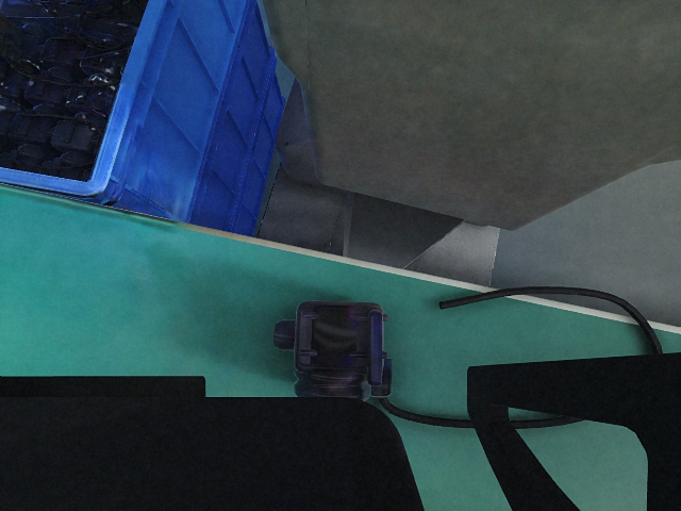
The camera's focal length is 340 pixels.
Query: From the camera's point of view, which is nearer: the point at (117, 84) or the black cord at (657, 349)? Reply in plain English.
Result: Between the black cord at (657, 349) and the point at (117, 84), the nearer to the camera turns out to be the black cord at (657, 349).
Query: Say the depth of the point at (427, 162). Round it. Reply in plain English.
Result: Relative to the camera, the point at (427, 162) sits at a depth of 8 inches.
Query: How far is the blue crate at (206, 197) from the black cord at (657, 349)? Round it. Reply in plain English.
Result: The direct distance between the blue crate at (206, 197) and the black cord at (657, 349) works out to 22 inches.
